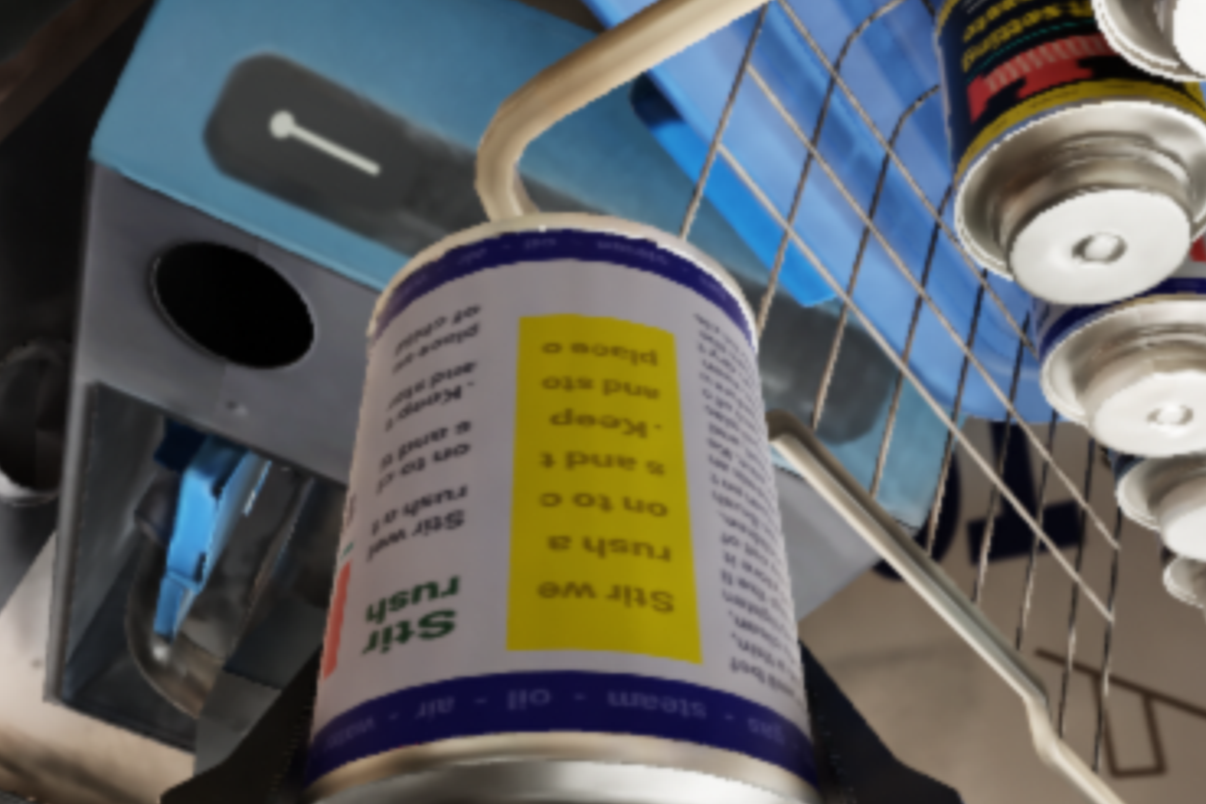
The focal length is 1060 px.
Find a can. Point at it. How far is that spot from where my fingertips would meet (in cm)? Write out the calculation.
Where the fingertips would meet: pixel (562, 643), depth ≈ 15.5 cm
Can: pixel (511, 681), depth ≈ 11.3 cm
Forward = object depth - fingertip depth = 11.3 - 15.5 = -4.2 cm
Right of the fingertips ≈ -0.5 cm
Down from the fingertips ≈ -0.8 cm
Straight-line distance = √(forward² + right² + down²) = √((-4.2)² + (-0.5)² + (-0.8)²) = 4.3 cm
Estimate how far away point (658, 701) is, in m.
0.114
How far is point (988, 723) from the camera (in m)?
0.924
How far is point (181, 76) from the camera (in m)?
0.494
